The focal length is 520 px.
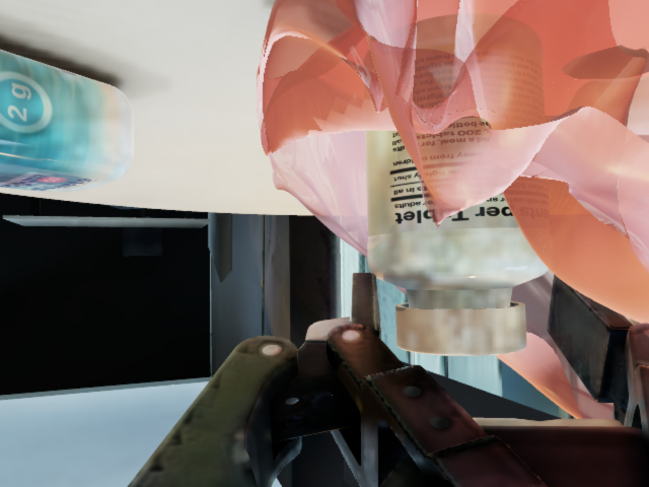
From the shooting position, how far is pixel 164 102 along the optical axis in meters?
0.224

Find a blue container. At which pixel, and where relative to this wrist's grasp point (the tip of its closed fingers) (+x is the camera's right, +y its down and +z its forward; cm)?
(34, 136), offset (-13.4, -5.0, -0.5)

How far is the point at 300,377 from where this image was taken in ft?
0.374

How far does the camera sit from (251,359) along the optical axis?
0.111 metres

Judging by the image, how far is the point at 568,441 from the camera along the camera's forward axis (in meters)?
0.088

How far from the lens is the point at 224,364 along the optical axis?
0.110m

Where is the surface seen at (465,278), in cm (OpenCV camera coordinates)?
(3.8, 0.9, 13.8)

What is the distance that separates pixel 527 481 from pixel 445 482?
1.1 cm

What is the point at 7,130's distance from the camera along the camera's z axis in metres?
0.156

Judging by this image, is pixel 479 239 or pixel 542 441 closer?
pixel 542 441

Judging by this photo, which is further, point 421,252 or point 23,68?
point 23,68

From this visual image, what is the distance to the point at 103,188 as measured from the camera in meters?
0.441

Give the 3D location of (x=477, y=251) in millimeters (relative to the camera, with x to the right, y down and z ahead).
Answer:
(40, 2, 135)

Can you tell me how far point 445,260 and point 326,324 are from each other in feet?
0.117

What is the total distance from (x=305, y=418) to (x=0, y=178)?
0.446 feet

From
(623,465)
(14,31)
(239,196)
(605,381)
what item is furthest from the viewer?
(239,196)

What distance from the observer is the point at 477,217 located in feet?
0.445
